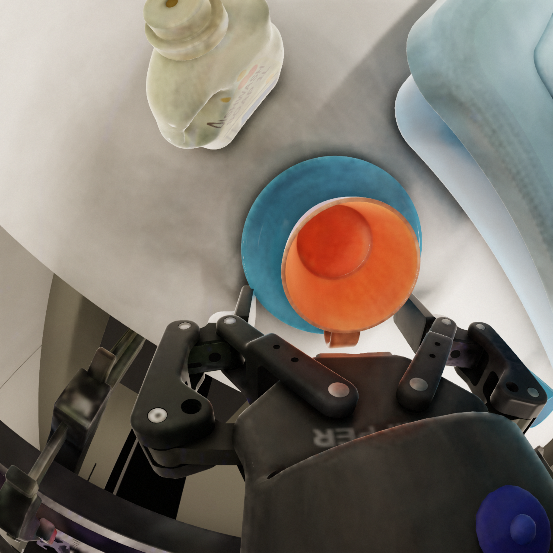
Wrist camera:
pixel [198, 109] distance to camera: 2.7 inches
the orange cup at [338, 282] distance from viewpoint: 5.9 inches
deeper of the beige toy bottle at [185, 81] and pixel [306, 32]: pixel [306, 32]
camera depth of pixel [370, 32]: 4.3 inches
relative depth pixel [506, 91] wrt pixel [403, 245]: -3.2 inches
